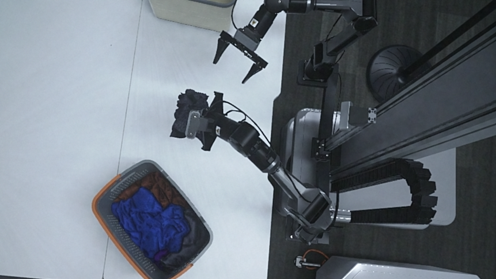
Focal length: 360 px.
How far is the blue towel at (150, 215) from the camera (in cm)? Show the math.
Real size ≈ 26.5 cm
Edges: (133, 194), (179, 250)
Size in pixels = √((179 - 133)² + (250 - 194)²) = 72 px
Depth = focal length · real size / size in pixels = 360 · 26.5 / 72 = 132.5 cm
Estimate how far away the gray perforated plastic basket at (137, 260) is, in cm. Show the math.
Real size ≈ 38.3 cm
Edges: (115, 176), (189, 268)
Size in pixels = √((189 - 115)² + (268 - 176)²) = 118 px
Depth = focal length · real size / size in pixels = 360 · 38.3 / 118 = 116.8 cm
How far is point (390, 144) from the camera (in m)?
1.013
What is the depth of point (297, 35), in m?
2.291
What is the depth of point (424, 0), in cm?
235.7
